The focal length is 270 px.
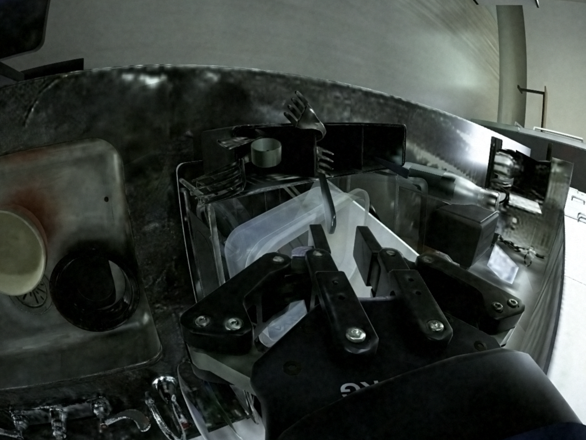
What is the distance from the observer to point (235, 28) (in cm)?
105.0

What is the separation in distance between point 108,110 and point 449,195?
0.63 metres

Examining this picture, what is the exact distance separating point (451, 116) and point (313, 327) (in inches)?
35.68

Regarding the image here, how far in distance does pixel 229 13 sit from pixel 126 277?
3.982 ft

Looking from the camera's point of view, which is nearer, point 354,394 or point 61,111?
point 354,394

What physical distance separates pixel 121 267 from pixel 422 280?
1.617ft

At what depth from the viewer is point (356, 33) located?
1.44 metres

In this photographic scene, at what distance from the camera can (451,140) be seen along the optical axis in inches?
30.55

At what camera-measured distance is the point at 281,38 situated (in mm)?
1193

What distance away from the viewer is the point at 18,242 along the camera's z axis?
305 mm

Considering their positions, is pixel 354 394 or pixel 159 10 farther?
pixel 159 10

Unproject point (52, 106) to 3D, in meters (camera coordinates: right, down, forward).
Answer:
(-0.291, -0.137, 0.218)

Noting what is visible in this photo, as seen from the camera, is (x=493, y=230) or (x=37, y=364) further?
(x=493, y=230)

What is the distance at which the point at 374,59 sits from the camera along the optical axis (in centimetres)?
159.0

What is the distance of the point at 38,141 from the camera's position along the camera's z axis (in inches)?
8.64

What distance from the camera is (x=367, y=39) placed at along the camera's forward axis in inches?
59.13

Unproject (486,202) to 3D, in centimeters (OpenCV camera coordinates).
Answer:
(39.9, -3.7, 46.5)
